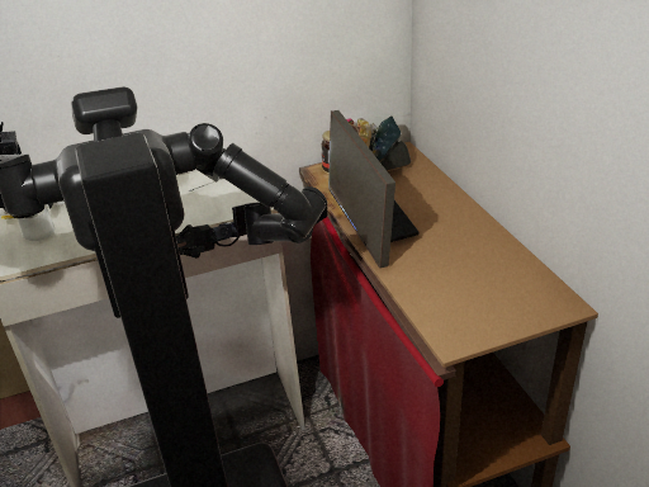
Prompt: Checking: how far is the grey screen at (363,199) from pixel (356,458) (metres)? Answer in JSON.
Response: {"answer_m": 1.15}

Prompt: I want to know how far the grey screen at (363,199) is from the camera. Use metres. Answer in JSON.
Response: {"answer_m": 2.21}

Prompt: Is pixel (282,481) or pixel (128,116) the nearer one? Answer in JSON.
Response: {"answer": "pixel (128,116)"}

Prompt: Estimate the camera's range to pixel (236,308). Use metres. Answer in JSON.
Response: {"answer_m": 2.96}

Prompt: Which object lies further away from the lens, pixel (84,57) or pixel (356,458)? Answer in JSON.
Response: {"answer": "pixel (356,458)"}

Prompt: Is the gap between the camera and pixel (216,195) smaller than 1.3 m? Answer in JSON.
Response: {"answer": false}

